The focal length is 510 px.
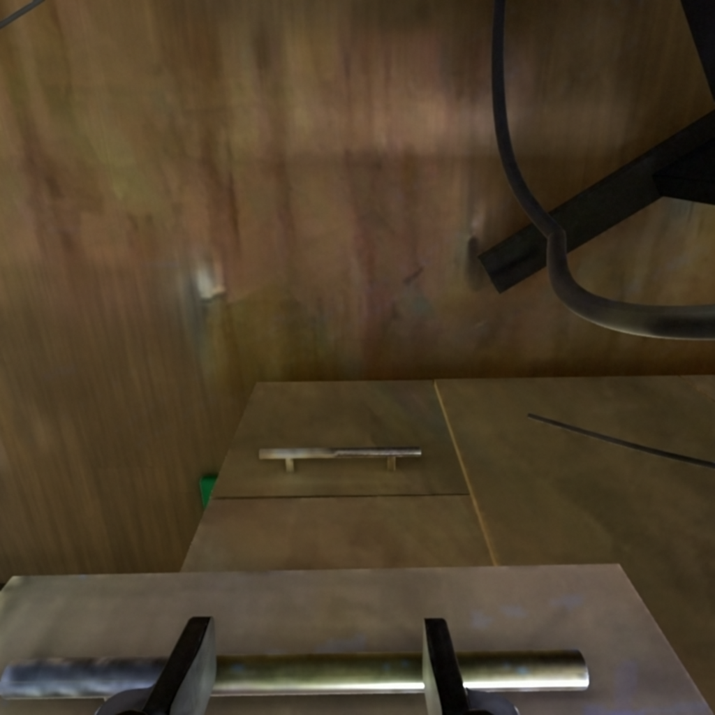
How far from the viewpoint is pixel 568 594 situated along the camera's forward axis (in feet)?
0.767

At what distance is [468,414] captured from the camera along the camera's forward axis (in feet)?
2.467

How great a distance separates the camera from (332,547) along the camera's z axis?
509 mm

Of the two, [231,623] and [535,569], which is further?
[535,569]

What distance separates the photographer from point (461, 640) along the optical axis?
0.213 metres

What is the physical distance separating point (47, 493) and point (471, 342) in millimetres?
915

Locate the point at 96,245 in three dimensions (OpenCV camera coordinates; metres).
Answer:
(-0.441, -0.189, 0.855)

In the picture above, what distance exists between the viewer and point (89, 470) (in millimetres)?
1032

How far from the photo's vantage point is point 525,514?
0.550 meters

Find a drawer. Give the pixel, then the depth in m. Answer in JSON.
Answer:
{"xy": [357, 441], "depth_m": 0.689}

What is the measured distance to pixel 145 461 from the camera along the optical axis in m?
1.024

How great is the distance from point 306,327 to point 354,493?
0.400 m

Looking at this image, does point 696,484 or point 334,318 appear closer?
point 696,484

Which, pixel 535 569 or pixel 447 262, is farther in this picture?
pixel 447 262

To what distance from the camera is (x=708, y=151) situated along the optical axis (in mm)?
711

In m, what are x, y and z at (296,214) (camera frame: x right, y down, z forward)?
(-0.101, -0.237, 0.838)

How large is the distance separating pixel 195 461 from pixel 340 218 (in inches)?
22.14

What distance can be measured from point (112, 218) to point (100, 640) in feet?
2.533
